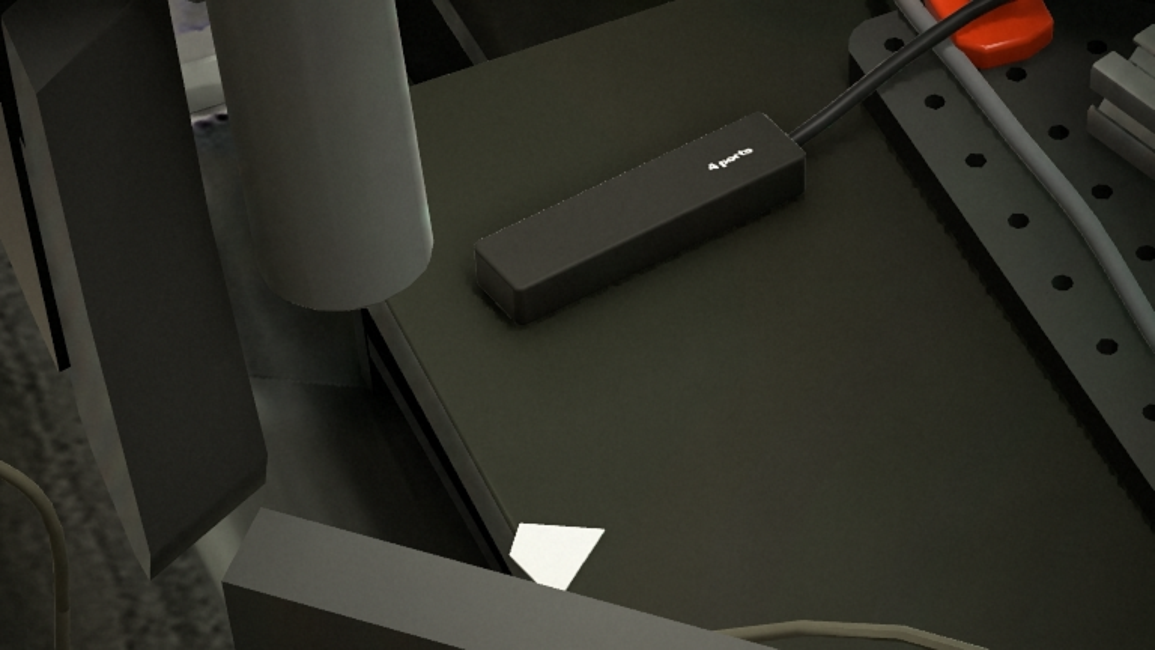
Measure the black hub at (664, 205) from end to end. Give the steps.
Physical size ≈ 9.7 cm
Edge pixels: (484, 291), (797, 143)
Size in pixels = √((797 − 484)² + (291 − 143)²) = 346 px
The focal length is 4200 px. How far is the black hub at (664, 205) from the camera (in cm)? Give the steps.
Distance from the camera = focal length × physical size / size in pixels = 4200 × 9.7 / 346 = 117.7 cm
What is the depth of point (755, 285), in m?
1.141
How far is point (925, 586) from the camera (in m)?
1.068
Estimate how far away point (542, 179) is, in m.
1.172
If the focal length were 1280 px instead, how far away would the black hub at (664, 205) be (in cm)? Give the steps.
Distance from the camera = focal length × physical size / size in pixels = 1280 × 9.7 / 346 = 35.9 cm
